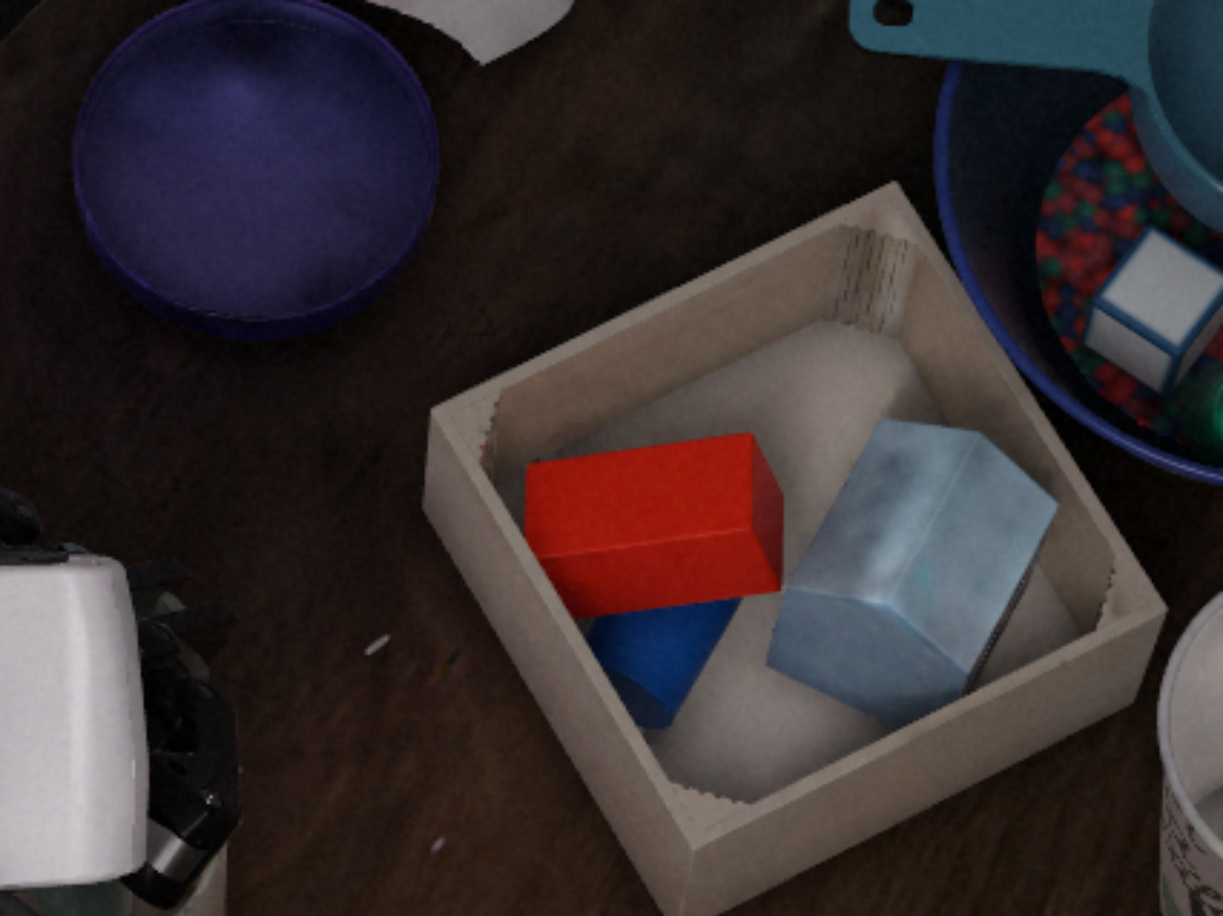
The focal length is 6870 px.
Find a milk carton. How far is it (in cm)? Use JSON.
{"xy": [931, 598], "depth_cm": 164.7}
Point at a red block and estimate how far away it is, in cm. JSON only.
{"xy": [584, 524], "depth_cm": 166.9}
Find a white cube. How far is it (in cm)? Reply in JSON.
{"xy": [1169, 302], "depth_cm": 170.9}
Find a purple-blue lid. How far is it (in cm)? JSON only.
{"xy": [300, 145], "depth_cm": 177.0}
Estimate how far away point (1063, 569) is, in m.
1.704
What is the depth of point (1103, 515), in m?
1.665
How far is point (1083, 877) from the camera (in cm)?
169.6
